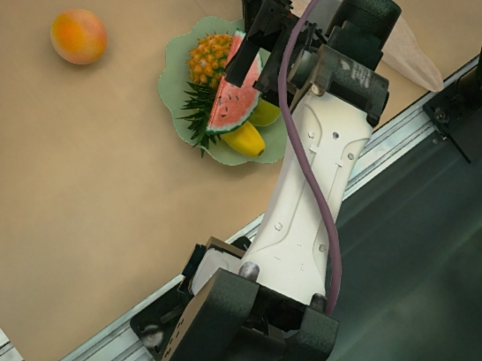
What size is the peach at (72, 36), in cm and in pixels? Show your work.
Actual size ≈ 7.5 cm
Edge pixels: (50, 36), (107, 36)
Size in pixels = 107 - 50 = 57 px
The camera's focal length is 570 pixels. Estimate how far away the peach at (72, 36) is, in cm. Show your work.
Depth = focal length × actual size / size in pixels = 570 × 7.5 / 57 = 75.0 cm
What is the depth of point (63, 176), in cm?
78.3
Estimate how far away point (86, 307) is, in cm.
74.7
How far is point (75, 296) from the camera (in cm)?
74.7
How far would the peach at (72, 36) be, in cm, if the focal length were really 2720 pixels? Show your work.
Depth = focal length × actual size / size in pixels = 2720 × 7.5 / 57 = 357.9 cm
